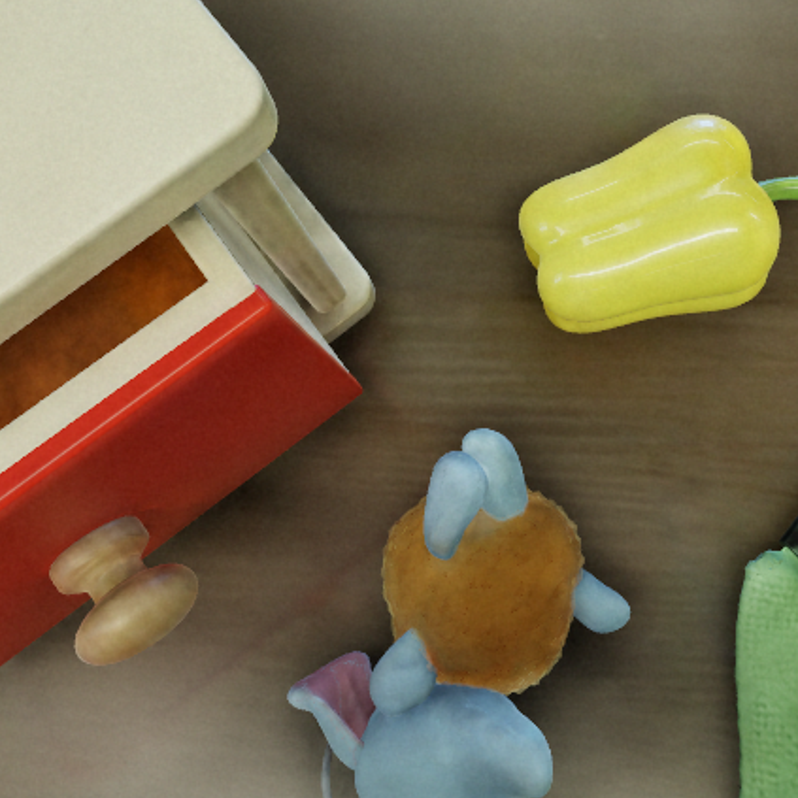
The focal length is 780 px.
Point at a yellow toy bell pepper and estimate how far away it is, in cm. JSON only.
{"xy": [685, 246], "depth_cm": 17.5}
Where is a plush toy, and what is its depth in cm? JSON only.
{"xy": [406, 734], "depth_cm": 16.2}
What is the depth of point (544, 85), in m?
0.23
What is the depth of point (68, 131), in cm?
10.9
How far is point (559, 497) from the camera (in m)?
0.20
